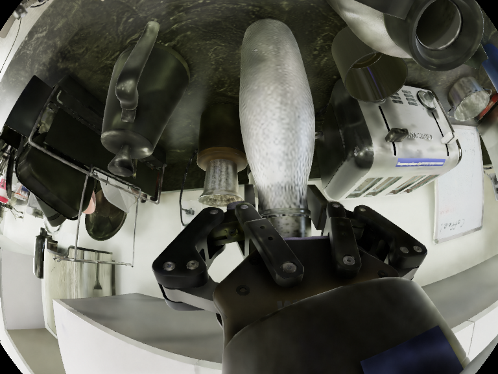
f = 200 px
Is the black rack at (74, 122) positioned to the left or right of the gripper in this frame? Left.
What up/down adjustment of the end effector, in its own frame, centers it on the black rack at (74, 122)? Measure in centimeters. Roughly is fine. Move the gripper 8 cm up.
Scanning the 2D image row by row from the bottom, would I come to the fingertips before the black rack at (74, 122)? Yes.
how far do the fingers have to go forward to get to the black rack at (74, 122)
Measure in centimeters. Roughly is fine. I'd say 16 cm.
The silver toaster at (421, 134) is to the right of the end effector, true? yes
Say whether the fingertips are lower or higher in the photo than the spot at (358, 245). The fingertips are higher in the photo.
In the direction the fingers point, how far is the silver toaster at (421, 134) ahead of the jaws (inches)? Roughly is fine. About 4 in.
